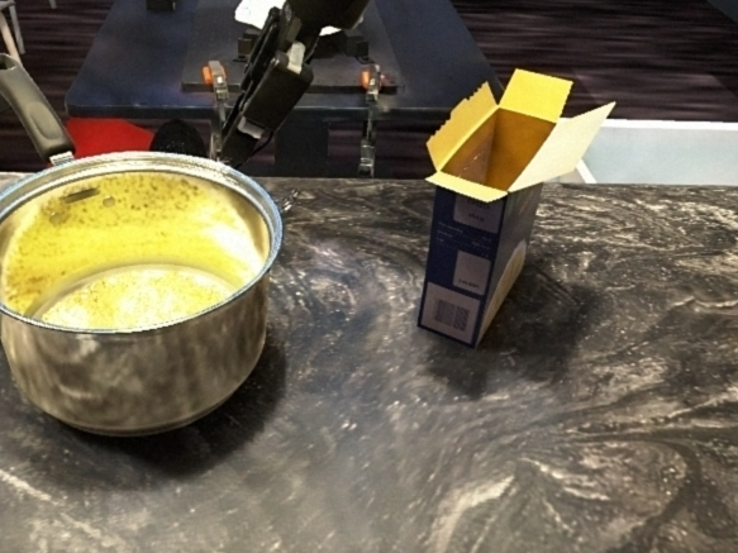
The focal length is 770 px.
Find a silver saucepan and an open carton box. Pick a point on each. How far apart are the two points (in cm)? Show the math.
Silver saucepan: pixel (95, 370), depth: about 39.6 cm
Open carton box: pixel (512, 163), depth: about 56.2 cm
Difference across the image: about 27.9 cm
Depth difference = 56.2 - 39.6 = 16.6 cm
Total distance = sqrt(difference across the image^2 + depth difference^2) = sqrt(27.9^2 + 16.6^2) = 32.5 cm
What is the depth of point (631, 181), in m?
0.956
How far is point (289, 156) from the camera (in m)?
1.161
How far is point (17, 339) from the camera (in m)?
0.403
